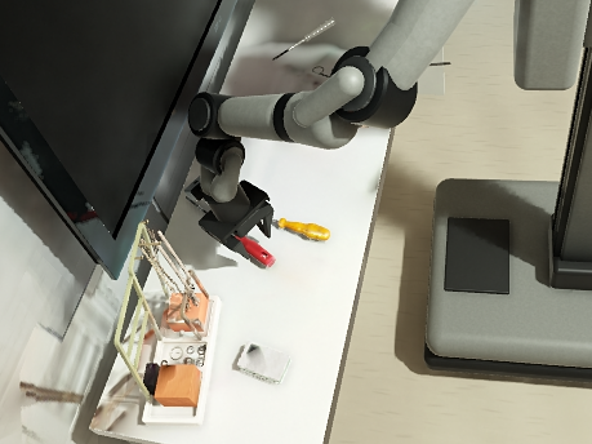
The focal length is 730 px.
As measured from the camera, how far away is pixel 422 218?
205.9 centimetres

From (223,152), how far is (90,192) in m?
0.191

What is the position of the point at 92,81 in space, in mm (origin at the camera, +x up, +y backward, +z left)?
(189, -987, 274)

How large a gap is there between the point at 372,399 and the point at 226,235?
2.904ft

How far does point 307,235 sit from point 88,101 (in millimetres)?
418

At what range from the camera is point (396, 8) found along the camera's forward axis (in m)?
0.776

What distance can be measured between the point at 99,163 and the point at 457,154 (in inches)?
52.94

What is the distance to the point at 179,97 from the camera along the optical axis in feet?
4.065

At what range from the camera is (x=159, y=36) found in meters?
1.150

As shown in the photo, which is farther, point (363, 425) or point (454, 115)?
point (454, 115)

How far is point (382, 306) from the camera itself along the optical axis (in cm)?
194.7

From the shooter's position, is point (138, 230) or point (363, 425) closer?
point (138, 230)

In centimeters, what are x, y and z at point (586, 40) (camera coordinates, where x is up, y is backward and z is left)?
(26.2, -103.1, -42.1)

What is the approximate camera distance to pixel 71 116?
3.130 ft

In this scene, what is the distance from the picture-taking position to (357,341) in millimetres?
1912

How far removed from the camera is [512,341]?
1631mm

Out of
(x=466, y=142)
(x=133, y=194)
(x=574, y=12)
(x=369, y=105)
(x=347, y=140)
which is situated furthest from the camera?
(x=466, y=142)
